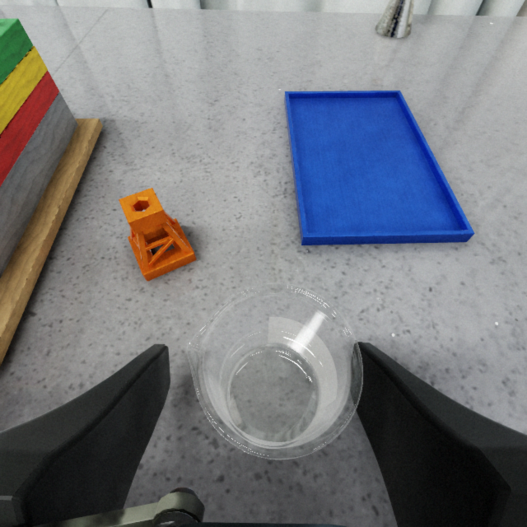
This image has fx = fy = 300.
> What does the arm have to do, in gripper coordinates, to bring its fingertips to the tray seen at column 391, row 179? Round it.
In the gripper's frame, the offset from the fingertips to the tray seen at column 391, row 179 is 0.09 m right, 0.07 m up and 0.11 m forward.
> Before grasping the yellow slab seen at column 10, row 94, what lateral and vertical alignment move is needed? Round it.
Needs 0.14 m left and 0.12 m up to point at the yellow slab seen at column 10, row 94.
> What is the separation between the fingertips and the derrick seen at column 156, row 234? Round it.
Distance is 0.10 m.
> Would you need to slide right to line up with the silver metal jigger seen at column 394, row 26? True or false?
True.
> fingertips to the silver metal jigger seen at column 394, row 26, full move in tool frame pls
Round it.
The TCP reaches the silver metal jigger seen at column 394, row 26 after a tool-frame translation of 0.15 m right, 0.23 m up and 0.29 m forward.
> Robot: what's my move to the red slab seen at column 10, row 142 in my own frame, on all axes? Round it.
To get to the red slab seen at column 10, row 142: 0.14 m left, 0.09 m up and 0.07 m forward.
